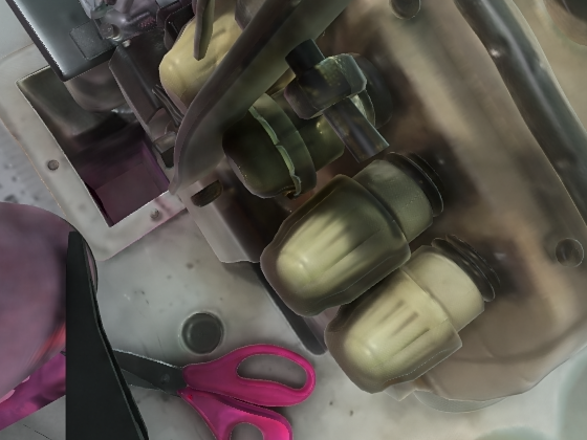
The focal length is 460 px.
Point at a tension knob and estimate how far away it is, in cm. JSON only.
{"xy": [424, 293], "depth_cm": 12.1}
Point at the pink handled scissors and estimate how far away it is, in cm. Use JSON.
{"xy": [200, 393], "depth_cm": 27.5}
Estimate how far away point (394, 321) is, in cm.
12.1
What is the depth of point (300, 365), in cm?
29.2
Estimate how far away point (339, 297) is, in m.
0.120
